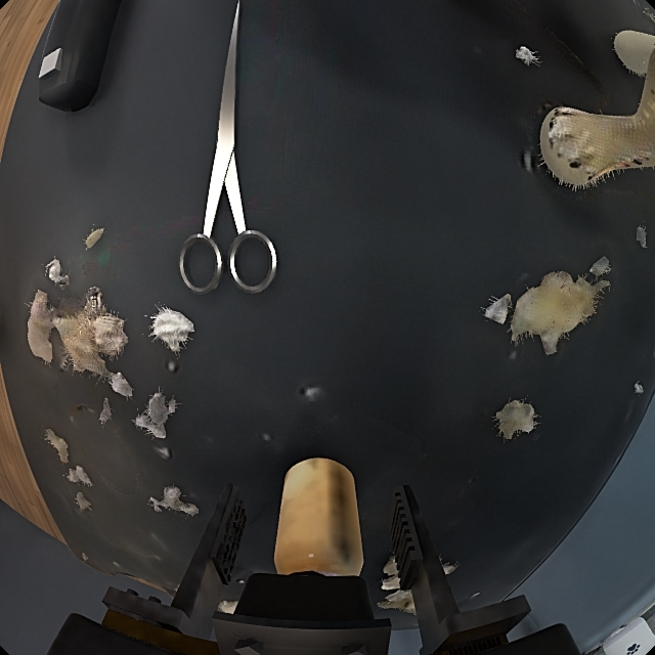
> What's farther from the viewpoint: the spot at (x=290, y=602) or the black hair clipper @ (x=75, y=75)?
black hair clipper @ (x=75, y=75)
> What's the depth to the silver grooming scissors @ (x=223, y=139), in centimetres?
12.2
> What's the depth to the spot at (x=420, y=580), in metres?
0.079
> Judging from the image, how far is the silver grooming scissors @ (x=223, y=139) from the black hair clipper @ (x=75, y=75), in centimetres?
9.9
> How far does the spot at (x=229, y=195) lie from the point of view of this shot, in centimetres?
13.1
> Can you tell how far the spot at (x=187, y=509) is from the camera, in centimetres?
18.0
